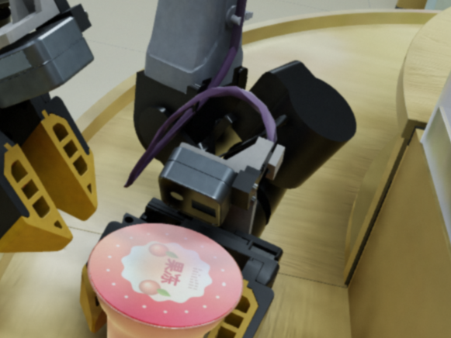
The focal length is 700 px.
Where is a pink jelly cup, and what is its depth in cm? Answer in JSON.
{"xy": [148, 290], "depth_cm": 37.9}
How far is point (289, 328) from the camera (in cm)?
50.1
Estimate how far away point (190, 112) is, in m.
0.510
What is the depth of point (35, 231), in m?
0.375
